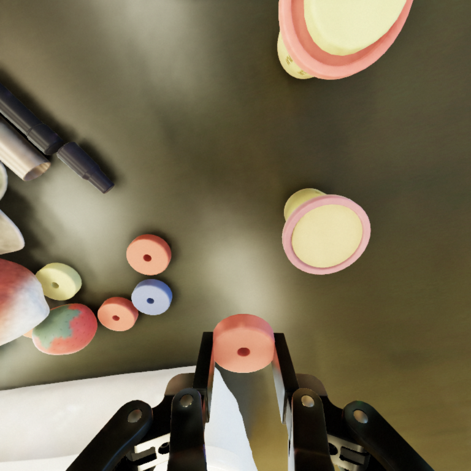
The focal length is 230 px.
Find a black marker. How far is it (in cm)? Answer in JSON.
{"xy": [43, 134], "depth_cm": 15.9}
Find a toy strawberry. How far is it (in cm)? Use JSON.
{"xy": [61, 322], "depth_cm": 20.9}
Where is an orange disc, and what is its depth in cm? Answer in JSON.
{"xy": [252, 339], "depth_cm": 12.7}
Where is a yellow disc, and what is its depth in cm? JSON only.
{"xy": [55, 279], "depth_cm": 21.5}
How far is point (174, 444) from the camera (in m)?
0.08
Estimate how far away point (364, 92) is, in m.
0.16
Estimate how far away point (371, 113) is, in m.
0.17
